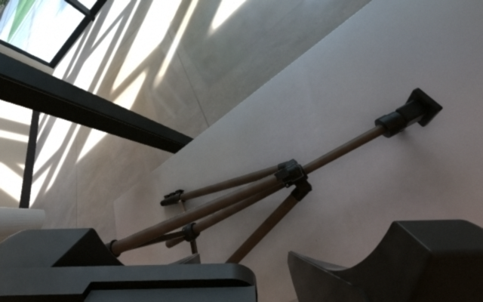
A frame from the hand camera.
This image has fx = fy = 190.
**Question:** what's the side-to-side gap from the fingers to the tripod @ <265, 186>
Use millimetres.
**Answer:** right: 35

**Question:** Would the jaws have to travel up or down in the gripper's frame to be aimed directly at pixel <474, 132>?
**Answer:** up

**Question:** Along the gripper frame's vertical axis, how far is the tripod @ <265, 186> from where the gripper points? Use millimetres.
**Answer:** down: 29

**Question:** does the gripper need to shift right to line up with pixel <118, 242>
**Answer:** No.

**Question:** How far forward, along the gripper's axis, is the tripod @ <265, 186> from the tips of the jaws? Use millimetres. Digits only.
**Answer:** 144

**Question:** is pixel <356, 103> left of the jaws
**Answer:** No.

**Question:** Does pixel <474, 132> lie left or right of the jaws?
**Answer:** right

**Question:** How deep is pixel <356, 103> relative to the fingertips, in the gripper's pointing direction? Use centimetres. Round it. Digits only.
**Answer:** 27

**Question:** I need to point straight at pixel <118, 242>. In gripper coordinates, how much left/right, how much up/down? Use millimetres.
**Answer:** left: 181, down: 100

